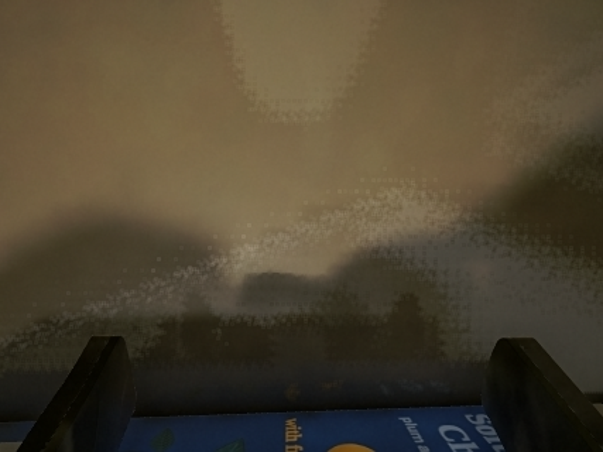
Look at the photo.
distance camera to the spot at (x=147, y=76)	0.134 metres
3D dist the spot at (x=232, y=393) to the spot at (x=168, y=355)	0.024 metres
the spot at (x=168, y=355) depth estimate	0.130 metres
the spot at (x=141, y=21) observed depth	0.135 metres
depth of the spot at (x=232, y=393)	0.130 metres
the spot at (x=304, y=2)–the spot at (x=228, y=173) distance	0.065 metres
